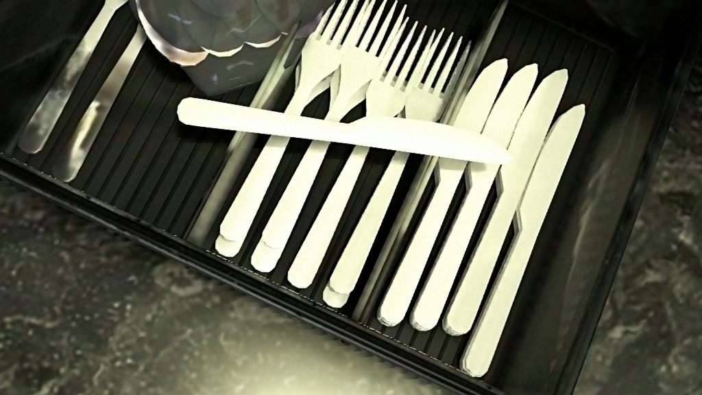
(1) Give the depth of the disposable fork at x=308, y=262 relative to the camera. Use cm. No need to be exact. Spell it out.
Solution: Forty-one centimetres.
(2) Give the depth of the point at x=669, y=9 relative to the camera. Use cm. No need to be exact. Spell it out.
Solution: Forty-three centimetres.
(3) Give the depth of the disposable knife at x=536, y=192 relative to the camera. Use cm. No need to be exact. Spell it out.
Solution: Forty-three centimetres.
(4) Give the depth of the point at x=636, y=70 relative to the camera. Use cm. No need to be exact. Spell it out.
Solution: Forty-five centimetres.
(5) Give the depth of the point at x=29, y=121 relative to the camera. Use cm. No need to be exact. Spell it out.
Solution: Forty-three centimetres.
